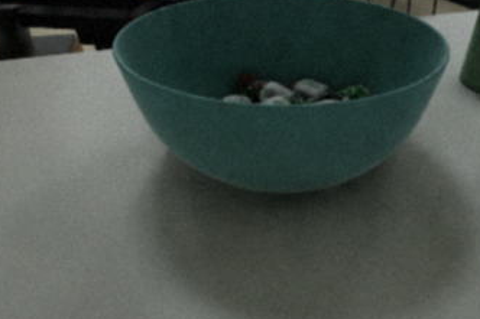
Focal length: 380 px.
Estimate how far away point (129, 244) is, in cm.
17.6
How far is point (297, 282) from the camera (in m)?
0.161
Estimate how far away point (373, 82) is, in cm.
25.9
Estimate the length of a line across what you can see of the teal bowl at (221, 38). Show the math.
Physical span ≈ 12.9 cm
Edges: (131, 93), (433, 93)
Apparent span = 433 − 131 = 302 px
